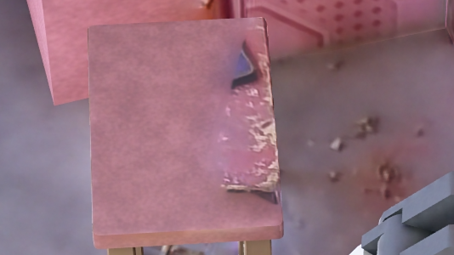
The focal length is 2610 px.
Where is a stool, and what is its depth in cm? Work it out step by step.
Pixel: (183, 92)
Endpoints: (92, 234), (283, 223)
Size in pixels = √((283 − 92)² + (234 − 223)²) = 191 px
True size ≈ 22.0 cm
Depth = focal length × true size ÷ size in pixels = 2610 × 22.0 ÷ 191 = 300.6 cm
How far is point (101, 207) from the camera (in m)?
3.021
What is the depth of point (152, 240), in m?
3.012
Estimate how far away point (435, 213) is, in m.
2.405
